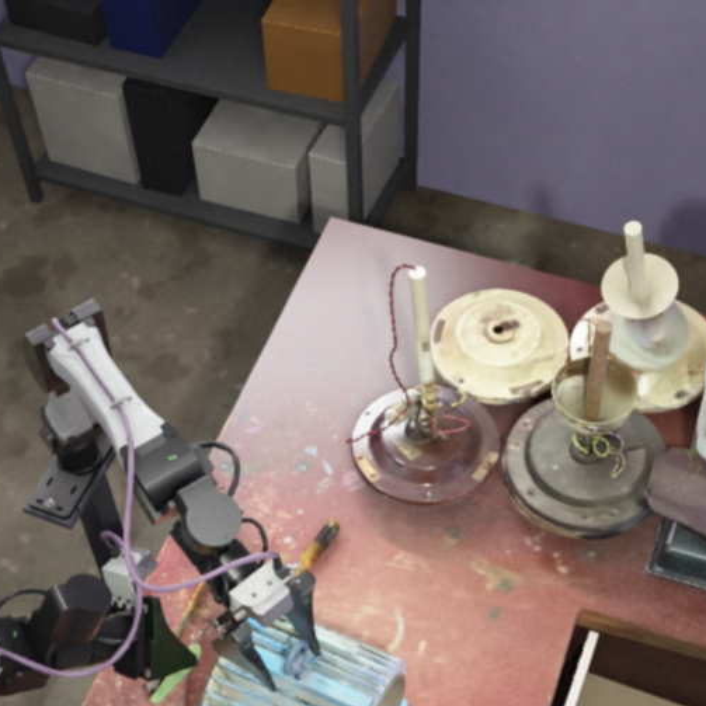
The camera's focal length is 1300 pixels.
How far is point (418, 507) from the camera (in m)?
1.829
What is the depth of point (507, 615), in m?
1.719
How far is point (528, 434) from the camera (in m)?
1.799
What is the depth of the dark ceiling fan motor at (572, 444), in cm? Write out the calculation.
True size ≈ 21.2 cm
Opposite edges: (502, 476), (641, 414)
Size in pixels = √((641 - 502)² + (476 - 414)²) = 152 px
Distance from the camera = focal length · true size / size in pixels = 1300 · 21.2 / 152 = 181.3 cm
